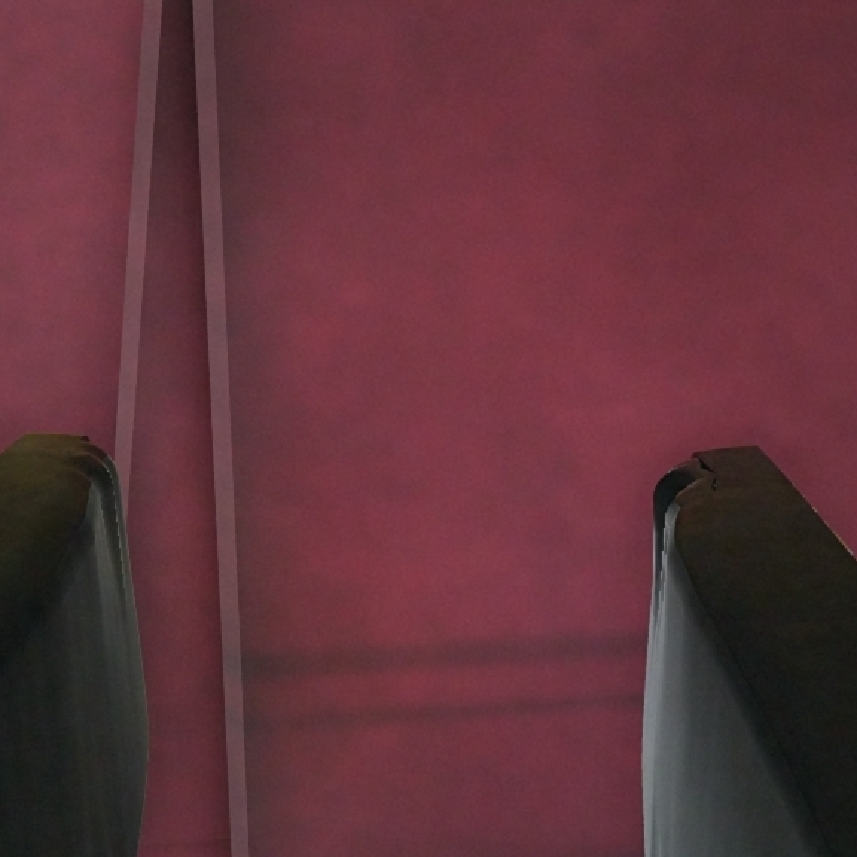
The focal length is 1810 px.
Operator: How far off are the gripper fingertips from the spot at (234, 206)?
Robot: Approximately 29 mm.
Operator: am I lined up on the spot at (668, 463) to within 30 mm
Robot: yes
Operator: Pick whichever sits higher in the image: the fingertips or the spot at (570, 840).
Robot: In the image, the fingertips appear higher than the spot at (570, 840).
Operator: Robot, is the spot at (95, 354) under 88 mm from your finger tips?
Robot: yes
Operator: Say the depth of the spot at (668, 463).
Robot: The spot at (668, 463) sits about 121 mm away.
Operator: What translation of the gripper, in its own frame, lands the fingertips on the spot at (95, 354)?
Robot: Move the gripper 27 mm to the left, 15 mm down and 56 mm forward.
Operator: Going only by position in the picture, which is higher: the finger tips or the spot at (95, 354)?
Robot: In the picture, the spot at (95, 354) appears higher than the finger tips.
